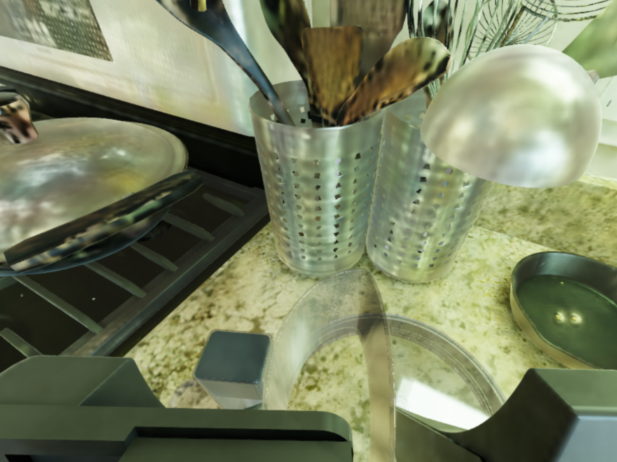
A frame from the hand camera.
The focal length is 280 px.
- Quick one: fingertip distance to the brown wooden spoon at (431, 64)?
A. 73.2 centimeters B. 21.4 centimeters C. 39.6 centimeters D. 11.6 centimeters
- B.
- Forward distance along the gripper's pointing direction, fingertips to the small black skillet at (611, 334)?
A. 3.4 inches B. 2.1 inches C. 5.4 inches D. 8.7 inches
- C.
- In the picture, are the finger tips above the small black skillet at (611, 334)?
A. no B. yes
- A.
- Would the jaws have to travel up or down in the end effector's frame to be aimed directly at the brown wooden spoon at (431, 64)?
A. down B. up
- B.
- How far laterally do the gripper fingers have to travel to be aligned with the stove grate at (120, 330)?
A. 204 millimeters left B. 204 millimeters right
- A.
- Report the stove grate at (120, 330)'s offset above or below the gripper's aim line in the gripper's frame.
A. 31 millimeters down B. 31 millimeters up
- A.
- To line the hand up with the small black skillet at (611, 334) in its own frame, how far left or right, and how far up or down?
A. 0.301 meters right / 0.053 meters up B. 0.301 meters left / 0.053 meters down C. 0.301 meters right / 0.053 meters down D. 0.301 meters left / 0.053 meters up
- C.
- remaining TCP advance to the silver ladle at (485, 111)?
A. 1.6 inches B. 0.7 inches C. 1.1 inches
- C.
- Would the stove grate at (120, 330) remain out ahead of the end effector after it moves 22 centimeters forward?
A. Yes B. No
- B.
